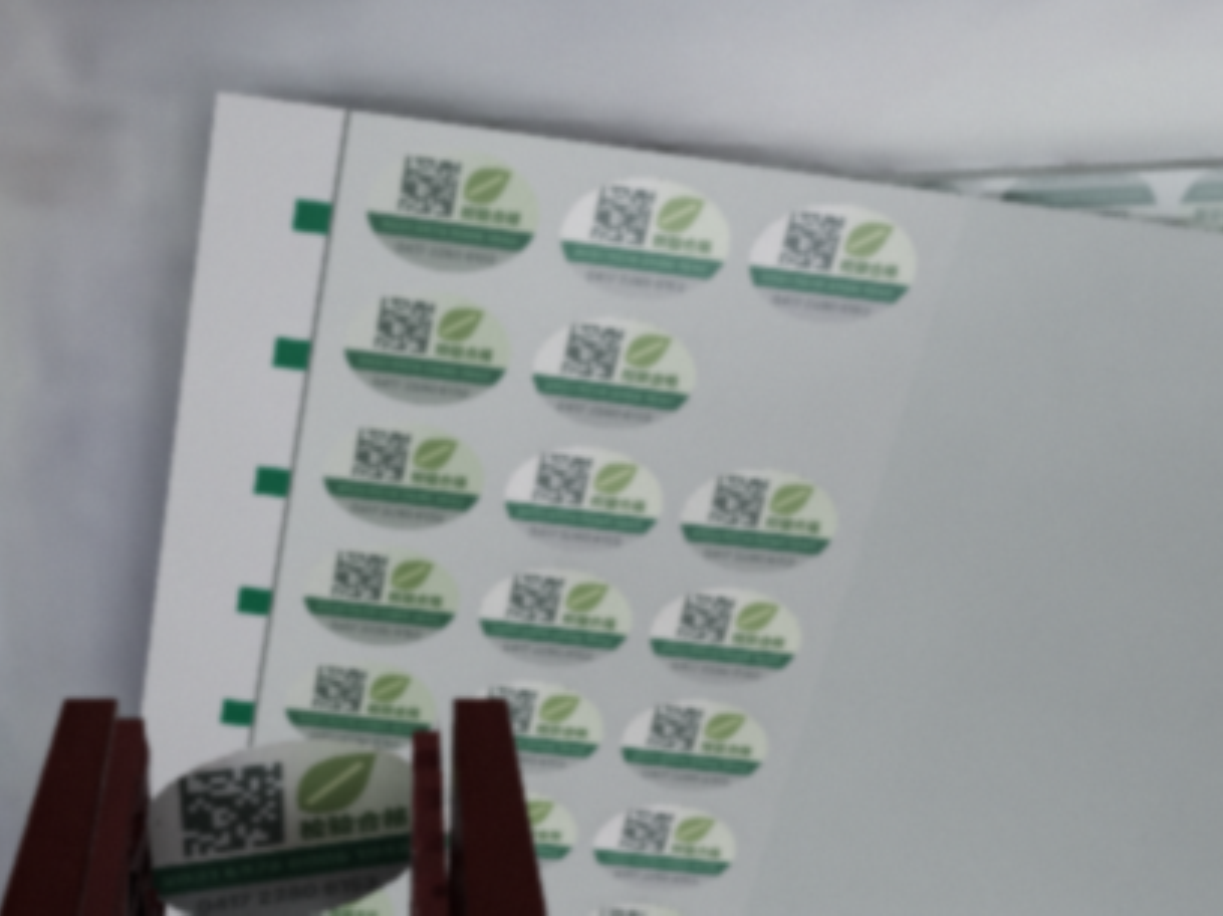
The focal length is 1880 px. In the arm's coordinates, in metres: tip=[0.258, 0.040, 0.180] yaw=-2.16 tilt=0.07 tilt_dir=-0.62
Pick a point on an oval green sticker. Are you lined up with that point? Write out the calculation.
Oval green sticker: at (634, 257)
Spot straight below the gripper: (323, 206)
Offset right in the image ≈ 0.042 m
Offset up in the image ≈ -0.008 m
Image right, in the arm's axes = (cos(yaw), sin(yaw)) = (cos(-2.16), sin(-2.16)) = (-0.556, -0.831)
Image up, in the arm's axes = (-sin(yaw), cos(yaw)) = (0.831, -0.556)
Move = offset right * image right + offset up * image up = 0.042 * (-0.556, -0.831) + (-0.008) * (0.831, -0.556) = (-0.030, -0.030) m
Goal = tip + move = (0.258, 0.040) + (-0.030, -0.030) = (0.228, 0.010) m
Length of the move = sqrt((-0.030)^2 + (-0.030)^2) = 0.042 m
Lined up (within 0.02 m)? 0.042 >= 0.02, so no
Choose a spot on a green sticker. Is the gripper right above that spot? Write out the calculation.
Green sticker: at (754, 513)
Spot straight below the gripper: (323, 206)
Offset right in the image ≈ 0.062 m
Offset up in the image ≈ -0.048 m
Image right, in the arm's axes = (cos(yaw), sin(yaw)) = (cos(-2.16), sin(-2.16)) = (-0.556, -0.831)
Image up, in the arm's axes = (-sin(yaw), cos(yaw)) = (0.831, -0.556)
Move = offset right * image right + offset up * image up = 0.062 * (-0.556, -0.831) + (-0.048) * (0.831, -0.556) = (-0.074, -0.025) m
Goal = tip + move = (0.258, 0.040) + (-0.074, -0.025) = (0.184, 0.015) m
Length of the move = sqrt((-0.074)^2 + (-0.025)^2) = 0.078 m
Lined up (within 0.02 m)? 0.078 >= 0.02, so no
